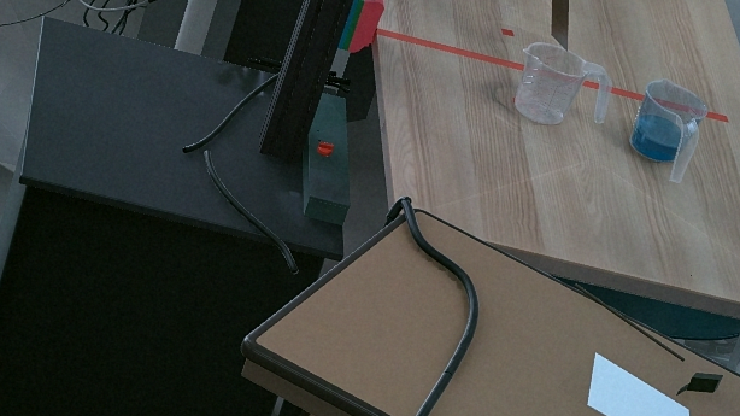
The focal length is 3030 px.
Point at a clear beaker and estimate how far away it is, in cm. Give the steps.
Position in the image: (658, 117)
Edge pixels: (656, 161), (681, 86)
Size in the image = √((681 - 656)² + (161 - 86)²) = 79 px
Actual size ≈ 11.7 cm
Distance from the camera = focal length × actual size / size in the image = 3030 × 11.7 / 79 = 448.7 cm
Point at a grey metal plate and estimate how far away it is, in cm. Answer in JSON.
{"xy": [559, 28], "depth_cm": 420.5}
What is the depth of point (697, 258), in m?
4.037
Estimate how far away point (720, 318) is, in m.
4.551
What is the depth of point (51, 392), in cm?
438.4
